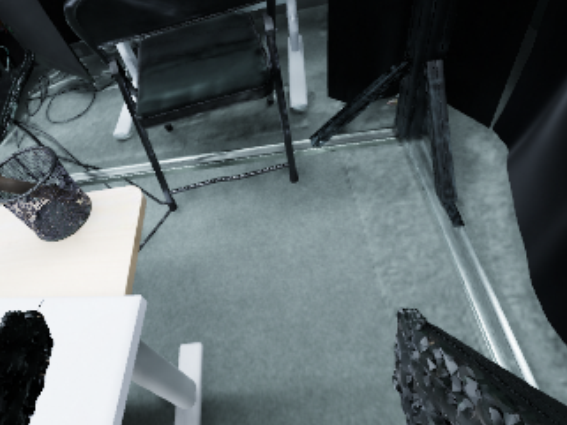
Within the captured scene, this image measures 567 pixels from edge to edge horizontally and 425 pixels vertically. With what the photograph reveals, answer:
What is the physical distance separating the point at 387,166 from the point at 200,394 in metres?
0.85

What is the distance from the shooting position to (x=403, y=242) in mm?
1106

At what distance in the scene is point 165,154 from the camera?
54.87 inches

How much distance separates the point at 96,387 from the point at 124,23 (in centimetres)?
71.4

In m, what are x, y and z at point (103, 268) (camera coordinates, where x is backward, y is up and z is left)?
(-0.438, -0.067, 0.224)

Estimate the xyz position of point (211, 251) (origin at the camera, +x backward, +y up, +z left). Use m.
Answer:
(-1.142, -0.111, 0.237)

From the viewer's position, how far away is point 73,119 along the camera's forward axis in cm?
159.0

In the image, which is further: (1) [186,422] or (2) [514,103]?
(2) [514,103]

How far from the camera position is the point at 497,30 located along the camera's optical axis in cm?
102.1

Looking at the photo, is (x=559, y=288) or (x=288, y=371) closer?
(x=559, y=288)

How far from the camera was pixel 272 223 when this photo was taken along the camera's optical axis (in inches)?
46.35

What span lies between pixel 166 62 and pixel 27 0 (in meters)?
0.86

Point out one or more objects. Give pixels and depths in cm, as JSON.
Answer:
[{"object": "black wire mesh cup", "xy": [50, 221], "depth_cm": 43.5}, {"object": "folding chair", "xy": [191, 0], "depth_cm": 72.3}]

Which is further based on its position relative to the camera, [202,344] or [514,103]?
[514,103]

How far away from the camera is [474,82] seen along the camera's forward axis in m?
1.17

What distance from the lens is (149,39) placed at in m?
1.10

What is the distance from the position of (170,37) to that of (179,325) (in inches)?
33.72

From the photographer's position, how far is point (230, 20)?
109.3cm
